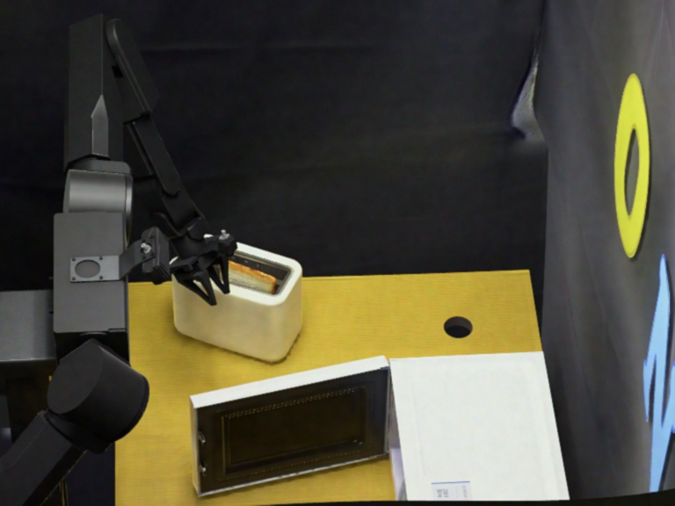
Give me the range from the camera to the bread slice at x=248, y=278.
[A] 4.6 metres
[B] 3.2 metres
[A]

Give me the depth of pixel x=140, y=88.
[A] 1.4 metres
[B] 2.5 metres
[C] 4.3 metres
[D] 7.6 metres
[C]

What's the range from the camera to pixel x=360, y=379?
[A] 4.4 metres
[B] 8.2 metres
[A]

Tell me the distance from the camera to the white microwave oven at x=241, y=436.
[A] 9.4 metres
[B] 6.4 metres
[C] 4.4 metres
[C]

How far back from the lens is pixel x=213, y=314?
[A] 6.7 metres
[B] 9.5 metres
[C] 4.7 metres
[C]

